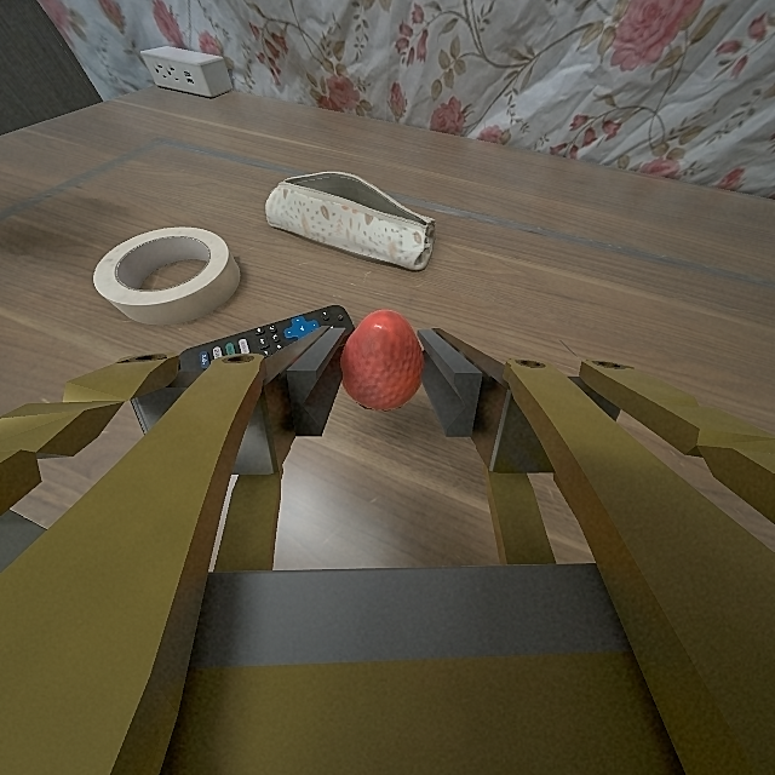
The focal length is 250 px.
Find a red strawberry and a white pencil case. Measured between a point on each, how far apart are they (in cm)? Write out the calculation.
Red strawberry: at (392, 373), depth ~ 10.4 cm
White pencil case: at (319, 212), depth ~ 27.3 cm
Gap across the image ~ 20.1 cm
Depth gap = 27.3 - 10.4 = 16.9 cm
Total distance = sqrt(gap across the image**2 + depth gap**2) = sqrt(20.1**2 + 16.9**2) = 26.3 cm
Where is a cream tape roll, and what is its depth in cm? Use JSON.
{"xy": [188, 298], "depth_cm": 21.9}
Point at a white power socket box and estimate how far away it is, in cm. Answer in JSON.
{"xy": [196, 65], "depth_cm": 47.4}
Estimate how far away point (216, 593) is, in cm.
1.7
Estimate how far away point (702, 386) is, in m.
0.23
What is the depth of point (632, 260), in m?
0.31
